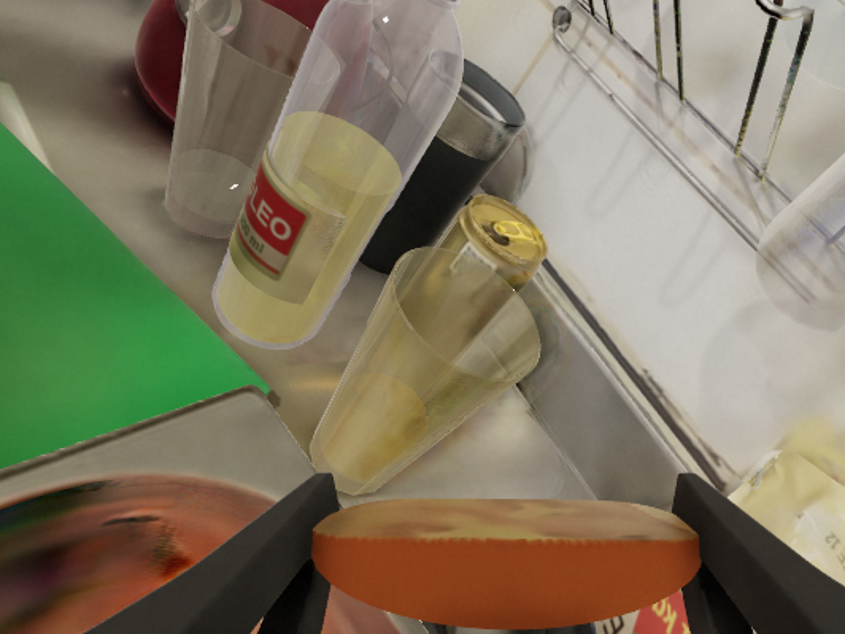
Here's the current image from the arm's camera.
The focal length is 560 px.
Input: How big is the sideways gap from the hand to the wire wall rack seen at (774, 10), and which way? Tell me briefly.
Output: Probably 0.092 m to the right.
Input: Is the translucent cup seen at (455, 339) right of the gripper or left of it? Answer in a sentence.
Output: It's left for the translucent cup seen at (455, 339).
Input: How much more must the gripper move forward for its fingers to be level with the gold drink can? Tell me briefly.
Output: 0.233 m or so.
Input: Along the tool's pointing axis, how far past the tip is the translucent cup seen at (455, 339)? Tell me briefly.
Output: Around 0.204 m to go.
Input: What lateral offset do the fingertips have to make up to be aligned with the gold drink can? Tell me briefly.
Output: About 0.004 m to the right.
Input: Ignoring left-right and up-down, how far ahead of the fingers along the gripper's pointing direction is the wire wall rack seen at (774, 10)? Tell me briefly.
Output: 0.144 m forward.
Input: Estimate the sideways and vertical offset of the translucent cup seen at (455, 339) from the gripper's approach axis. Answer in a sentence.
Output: Move 0.030 m to the left and 0.083 m down.
